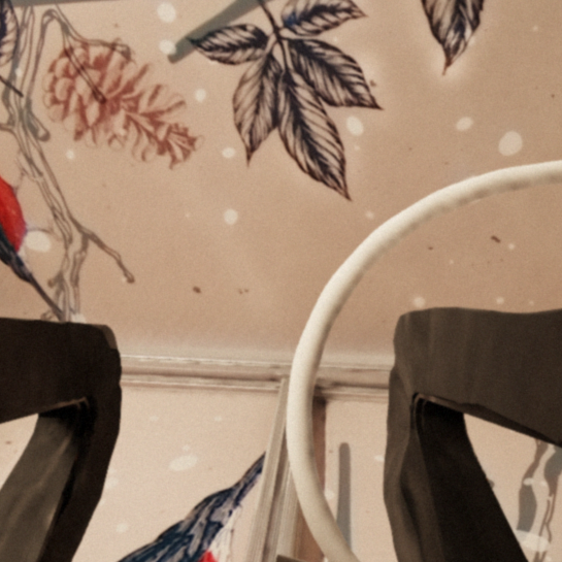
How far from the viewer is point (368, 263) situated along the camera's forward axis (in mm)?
86

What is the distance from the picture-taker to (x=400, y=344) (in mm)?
81

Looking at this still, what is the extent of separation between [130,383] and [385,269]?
0.326m

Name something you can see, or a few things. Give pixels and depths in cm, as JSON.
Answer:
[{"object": "white paper bag", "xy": [373, 253], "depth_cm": 8.6}]

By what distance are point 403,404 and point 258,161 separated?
56.3cm

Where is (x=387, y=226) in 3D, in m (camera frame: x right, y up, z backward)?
(0.015, 0.008, -0.087)

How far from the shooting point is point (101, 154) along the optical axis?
63.5 cm

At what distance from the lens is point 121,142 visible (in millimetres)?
628

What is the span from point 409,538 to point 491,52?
58.8 centimetres

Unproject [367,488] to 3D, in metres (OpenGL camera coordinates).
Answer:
(0.081, -0.194, -0.563)

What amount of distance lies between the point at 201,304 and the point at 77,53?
29.5cm

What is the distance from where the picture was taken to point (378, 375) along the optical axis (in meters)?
0.680

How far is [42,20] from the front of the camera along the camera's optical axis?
591mm

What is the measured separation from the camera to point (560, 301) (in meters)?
0.654

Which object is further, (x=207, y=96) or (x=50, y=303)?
(x=50, y=303)

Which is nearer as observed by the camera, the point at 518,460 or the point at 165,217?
the point at 518,460

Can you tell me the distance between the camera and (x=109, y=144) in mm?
630

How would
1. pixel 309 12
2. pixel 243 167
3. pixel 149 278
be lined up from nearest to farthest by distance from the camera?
pixel 309 12 < pixel 243 167 < pixel 149 278
